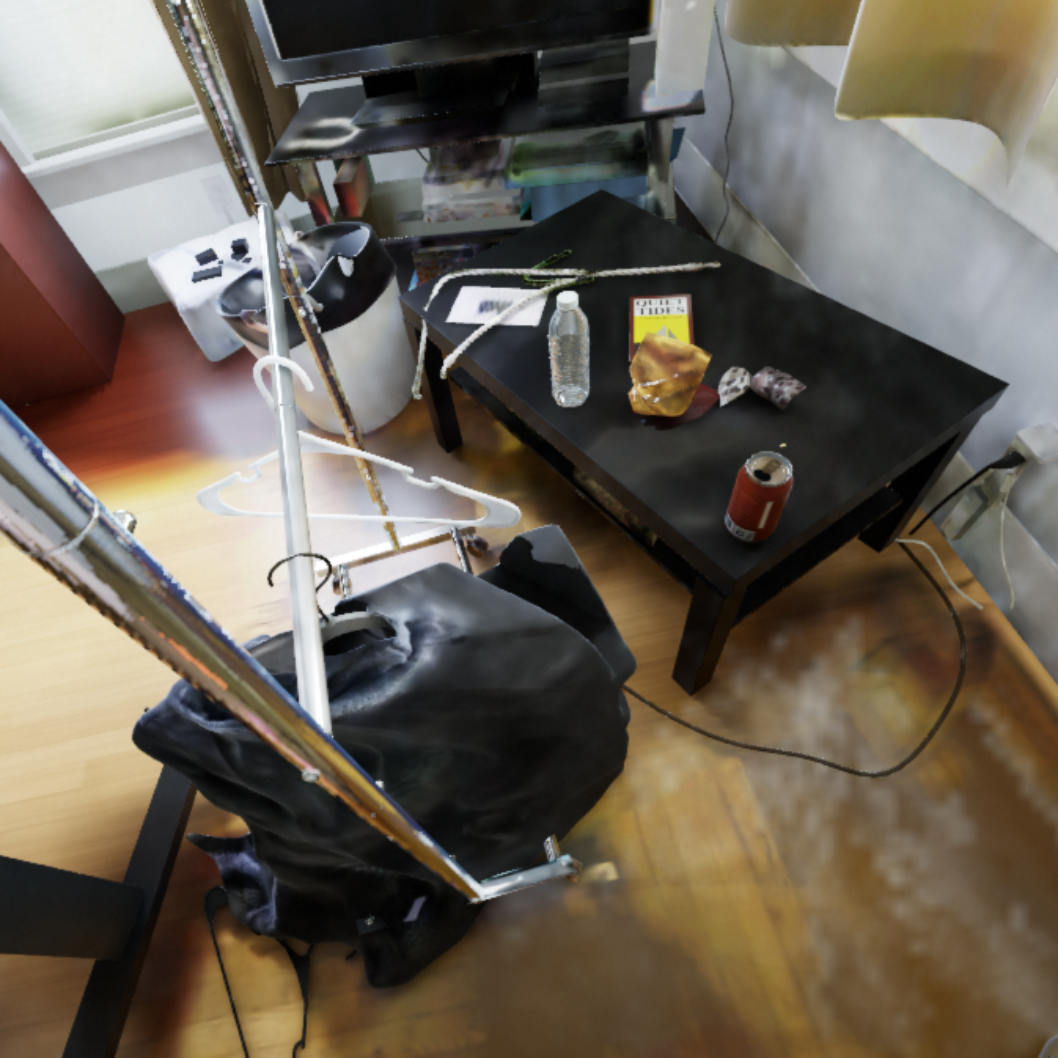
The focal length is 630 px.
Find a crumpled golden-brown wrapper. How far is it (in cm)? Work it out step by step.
Location: (657, 374)
Edge pixels: (647, 414), (679, 341)
Size in the image = √((679 − 647)² + (414 − 341)²) = 80 px
Physical size ≈ 12.1 cm
Depth = focal length × physical size / size in the image = 630 × 12.1 / 80 = 95.3 cm
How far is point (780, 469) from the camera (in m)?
0.796
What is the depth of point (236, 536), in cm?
163.5
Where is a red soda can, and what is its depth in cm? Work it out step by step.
Location: (761, 494)
Edge pixels: (740, 540), (776, 452)
Size in the image = √((776 − 740)² + (540 − 452)²) = 95 px
Physical size ≈ 12.8 cm
Depth = focal length × physical size / size in the image = 630 × 12.8 / 95 = 84.9 cm
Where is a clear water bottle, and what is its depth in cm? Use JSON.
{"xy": [571, 329], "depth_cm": 94.7}
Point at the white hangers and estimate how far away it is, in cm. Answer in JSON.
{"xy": [308, 442], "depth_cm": 66.4}
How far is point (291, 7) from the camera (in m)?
1.517
